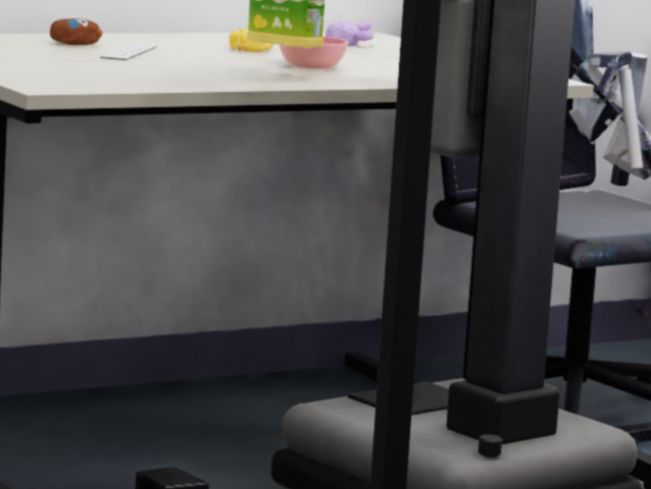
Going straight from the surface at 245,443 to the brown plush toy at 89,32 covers 0.86 m.
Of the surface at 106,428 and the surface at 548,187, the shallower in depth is the surface at 548,187.
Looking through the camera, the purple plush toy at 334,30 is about 5.05 m away.
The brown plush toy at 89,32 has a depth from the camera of 4.77 m.
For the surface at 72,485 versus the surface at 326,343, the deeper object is the surface at 326,343.
